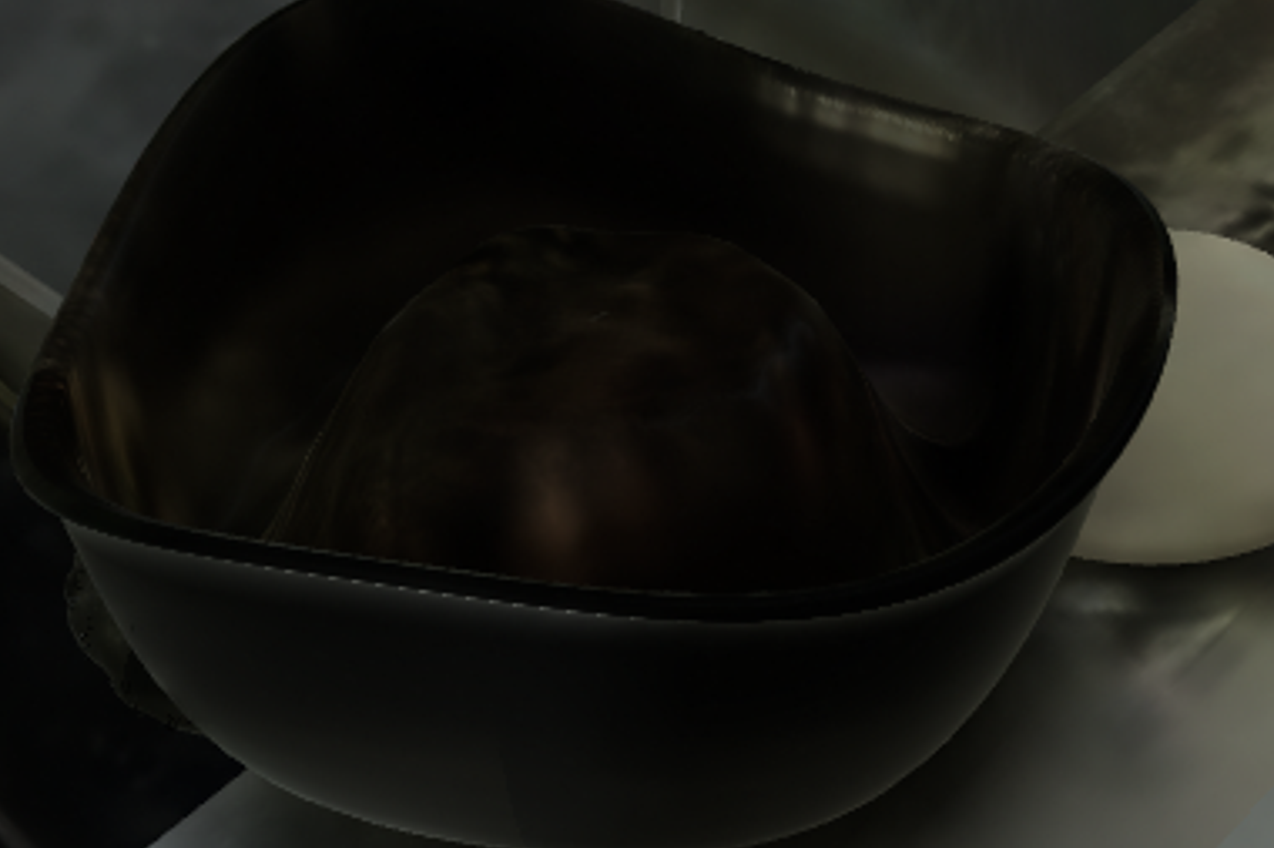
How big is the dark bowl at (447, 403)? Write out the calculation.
Physical size ~ 10.1 cm
Edge pixels: (75, 274), (1052, 592)
Size in the image = sqrt((1052 - 75)**2 + (592 - 274)**2) = 1027 px
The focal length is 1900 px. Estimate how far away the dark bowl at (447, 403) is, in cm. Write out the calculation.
Depth = focal length * physical size / size in the image = 1900 * 10.1 / 1027 = 18.7 cm
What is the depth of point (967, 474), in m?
0.217
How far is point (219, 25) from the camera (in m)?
0.847
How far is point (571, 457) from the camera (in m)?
0.174
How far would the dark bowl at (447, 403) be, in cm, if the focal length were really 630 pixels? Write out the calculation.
Depth = focal length * physical size / size in the image = 630 * 10.1 / 1027 = 6.2 cm
